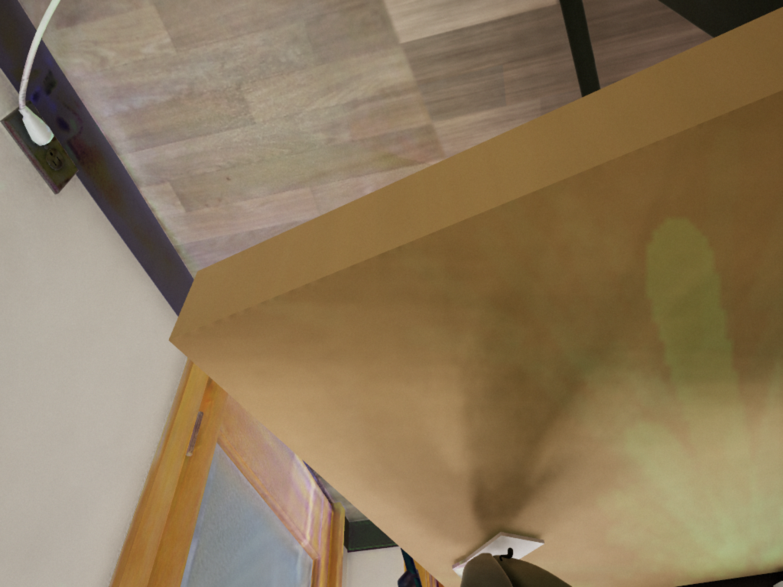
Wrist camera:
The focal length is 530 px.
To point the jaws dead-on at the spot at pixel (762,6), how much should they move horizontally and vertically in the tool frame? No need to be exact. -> Jog 5 in right and 8 in up.
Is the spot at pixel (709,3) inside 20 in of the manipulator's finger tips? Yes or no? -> yes
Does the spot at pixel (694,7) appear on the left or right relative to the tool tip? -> The spot at pixel (694,7)? right.
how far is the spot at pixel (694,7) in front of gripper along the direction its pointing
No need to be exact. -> 5 in.
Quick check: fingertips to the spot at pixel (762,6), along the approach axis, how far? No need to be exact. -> About 3 in.
